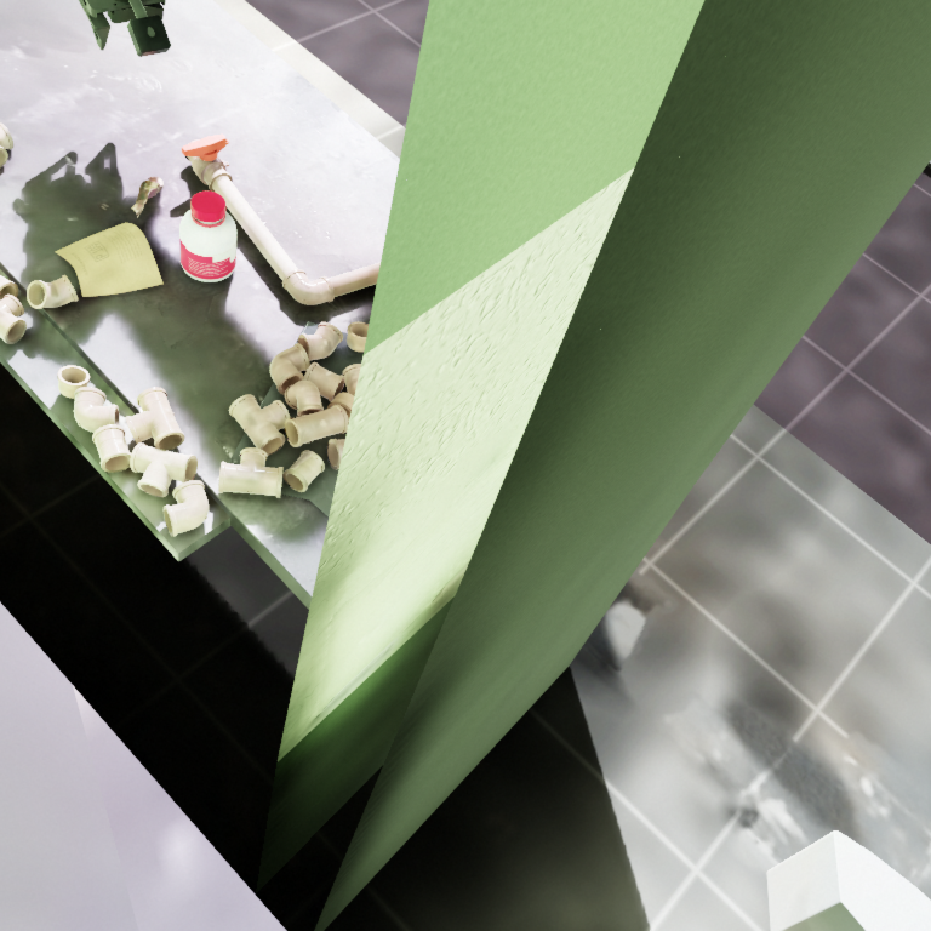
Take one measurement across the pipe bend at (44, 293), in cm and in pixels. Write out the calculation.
Physical size ≈ 5.6 cm
Endpoints: (26, 297), (73, 288)
Apparent size = √((73 − 26)² + (297 − 288)²) = 48 px
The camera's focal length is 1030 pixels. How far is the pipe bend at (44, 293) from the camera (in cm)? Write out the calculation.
Distance = focal length × physical size ÷ apparent size = 1030 × 5.6 ÷ 48 = 120.2 cm
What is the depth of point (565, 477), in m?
0.60
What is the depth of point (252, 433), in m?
1.21
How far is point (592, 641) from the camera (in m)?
2.01
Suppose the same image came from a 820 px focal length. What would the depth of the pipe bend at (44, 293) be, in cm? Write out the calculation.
Distance = focal length × physical size ÷ apparent size = 820 × 5.6 ÷ 48 = 95.7 cm
